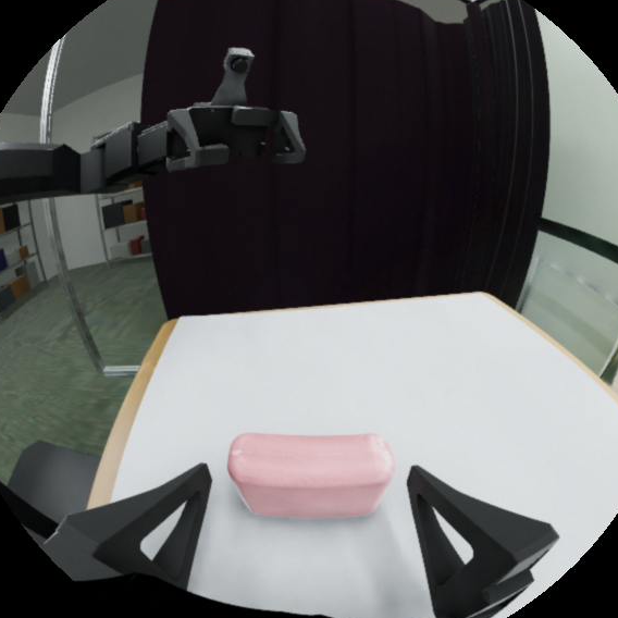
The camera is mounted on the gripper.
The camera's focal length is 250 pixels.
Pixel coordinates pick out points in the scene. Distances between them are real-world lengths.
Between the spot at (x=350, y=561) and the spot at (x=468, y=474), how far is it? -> around 0.097 metres
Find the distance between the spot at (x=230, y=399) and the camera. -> around 0.199 metres
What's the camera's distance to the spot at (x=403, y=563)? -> around 0.081 metres
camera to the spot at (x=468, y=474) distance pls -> around 0.124 metres
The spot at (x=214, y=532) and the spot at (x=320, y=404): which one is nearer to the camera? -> the spot at (x=214, y=532)
